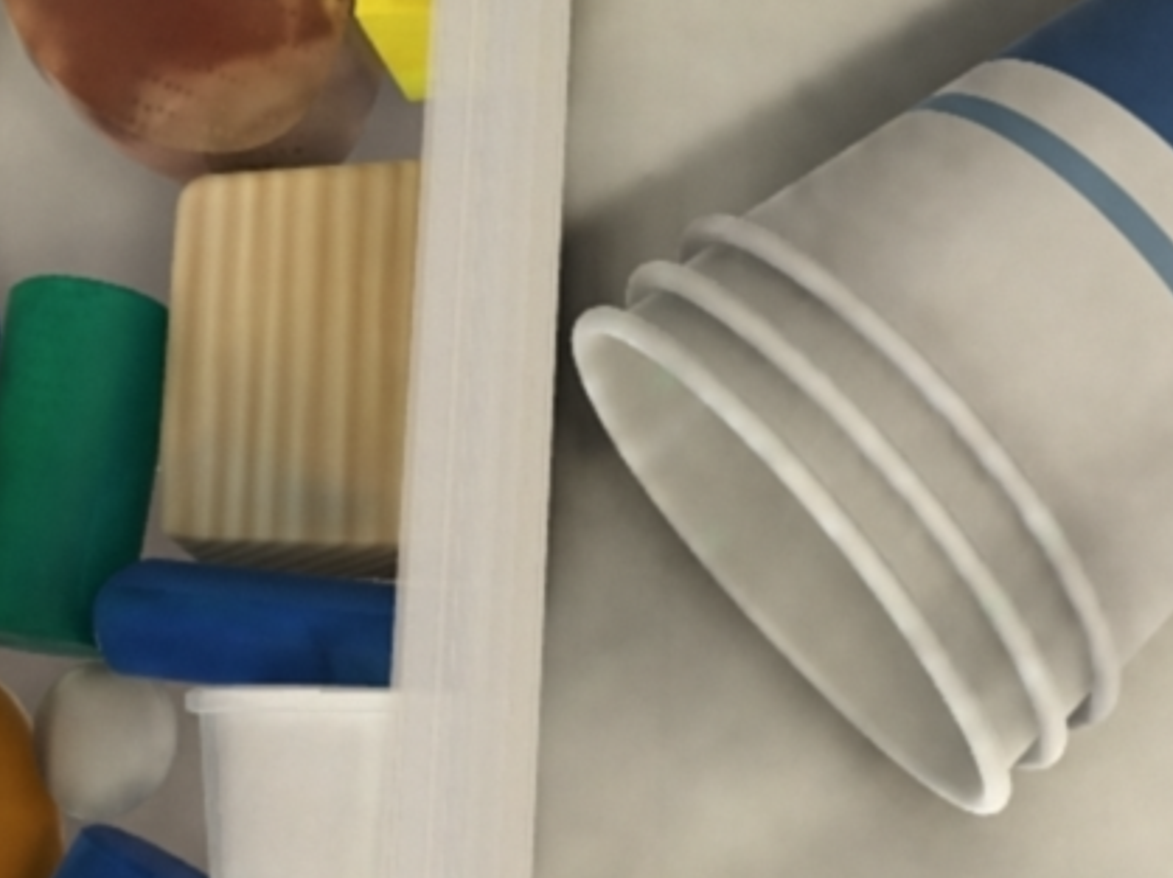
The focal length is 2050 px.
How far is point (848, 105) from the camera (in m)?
0.348
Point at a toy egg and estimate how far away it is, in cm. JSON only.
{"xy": [102, 764], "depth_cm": 33.8}
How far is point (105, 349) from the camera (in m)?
0.336
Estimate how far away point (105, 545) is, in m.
0.335
